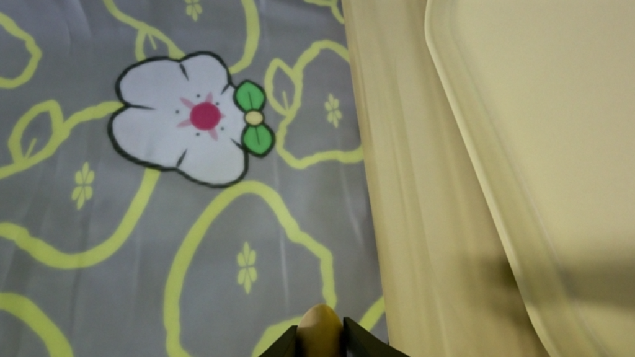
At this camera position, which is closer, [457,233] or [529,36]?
[529,36]

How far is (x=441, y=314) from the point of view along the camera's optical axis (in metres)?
0.140

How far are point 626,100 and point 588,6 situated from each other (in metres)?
0.035

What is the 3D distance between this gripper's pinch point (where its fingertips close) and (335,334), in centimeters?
1.6

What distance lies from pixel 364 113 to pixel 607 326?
0.228 metres

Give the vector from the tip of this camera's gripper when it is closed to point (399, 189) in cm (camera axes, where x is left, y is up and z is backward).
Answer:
(-7.7, 6.1, -9.5)

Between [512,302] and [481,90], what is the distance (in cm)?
11.1

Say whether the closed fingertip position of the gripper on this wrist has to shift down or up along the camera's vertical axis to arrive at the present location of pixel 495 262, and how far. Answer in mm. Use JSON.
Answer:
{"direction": "up", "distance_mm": 27}

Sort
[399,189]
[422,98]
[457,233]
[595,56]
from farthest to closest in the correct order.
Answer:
[399,189]
[422,98]
[457,233]
[595,56]

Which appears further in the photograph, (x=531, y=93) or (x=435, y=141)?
(x=435, y=141)

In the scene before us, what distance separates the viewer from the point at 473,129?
0.097 meters

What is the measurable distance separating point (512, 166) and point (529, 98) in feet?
0.099

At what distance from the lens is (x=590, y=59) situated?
0.215 ft

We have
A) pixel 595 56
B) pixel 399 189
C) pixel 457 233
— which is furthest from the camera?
pixel 399 189

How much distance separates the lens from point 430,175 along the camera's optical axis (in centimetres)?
14.2

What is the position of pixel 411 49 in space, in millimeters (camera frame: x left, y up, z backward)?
(-77, 105, -153)

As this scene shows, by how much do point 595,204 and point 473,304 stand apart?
0.084 m

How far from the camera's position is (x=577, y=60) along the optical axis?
0.068m

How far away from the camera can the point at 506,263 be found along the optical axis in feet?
0.317

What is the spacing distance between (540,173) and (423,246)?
95mm

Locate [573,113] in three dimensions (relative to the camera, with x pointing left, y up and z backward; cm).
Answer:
(-9.5, 2.4, -7.0)

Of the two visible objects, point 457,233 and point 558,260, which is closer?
point 558,260

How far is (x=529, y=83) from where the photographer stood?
0.267 ft

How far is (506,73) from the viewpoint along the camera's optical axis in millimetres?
89

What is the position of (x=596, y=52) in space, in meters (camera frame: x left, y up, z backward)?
(-0.095, 0.043, -0.064)

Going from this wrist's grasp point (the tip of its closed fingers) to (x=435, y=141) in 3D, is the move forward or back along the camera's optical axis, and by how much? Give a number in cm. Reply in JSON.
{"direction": "forward", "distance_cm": 4.9}

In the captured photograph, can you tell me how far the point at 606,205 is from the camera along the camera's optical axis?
64 millimetres
